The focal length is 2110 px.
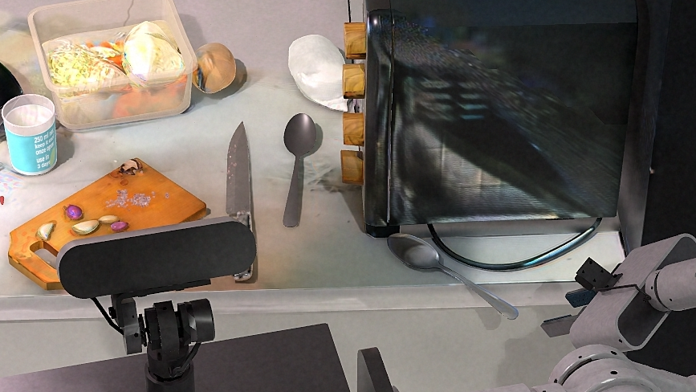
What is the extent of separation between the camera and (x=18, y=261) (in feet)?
8.40

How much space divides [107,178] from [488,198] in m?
0.49

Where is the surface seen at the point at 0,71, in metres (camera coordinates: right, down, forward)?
(-0.457, -0.163, 2.771)

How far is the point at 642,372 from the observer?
1.92 meters

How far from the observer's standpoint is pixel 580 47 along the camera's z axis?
242.7cm

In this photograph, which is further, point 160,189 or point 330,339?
point 160,189

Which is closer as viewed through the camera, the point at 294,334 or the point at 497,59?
the point at 294,334

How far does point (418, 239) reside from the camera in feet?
8.51

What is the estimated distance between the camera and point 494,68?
244.2 centimetres

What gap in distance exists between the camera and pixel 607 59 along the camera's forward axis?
2.44 meters

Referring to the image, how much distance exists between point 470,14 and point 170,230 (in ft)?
2.79

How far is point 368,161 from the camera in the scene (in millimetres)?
2531

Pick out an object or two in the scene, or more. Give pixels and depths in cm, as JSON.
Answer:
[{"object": "black cable", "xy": [488, 267], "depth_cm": 256.7}, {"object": "translucent food container", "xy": [90, 108], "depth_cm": 274.2}, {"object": "large kitchen knife", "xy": [237, 154], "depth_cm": 272.8}, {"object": "white packet", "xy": [319, 77], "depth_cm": 280.6}, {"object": "turquoise white cup", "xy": [25, 139], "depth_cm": 265.5}, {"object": "grey spoon", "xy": [428, 255], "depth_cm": 258.4}]

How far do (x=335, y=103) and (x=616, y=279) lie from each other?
0.57 meters

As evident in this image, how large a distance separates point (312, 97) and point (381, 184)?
0.30 metres

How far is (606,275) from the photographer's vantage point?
7.846 ft

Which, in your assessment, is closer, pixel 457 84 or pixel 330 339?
pixel 330 339

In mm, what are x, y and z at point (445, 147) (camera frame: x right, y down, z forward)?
(117, -58, 2517)
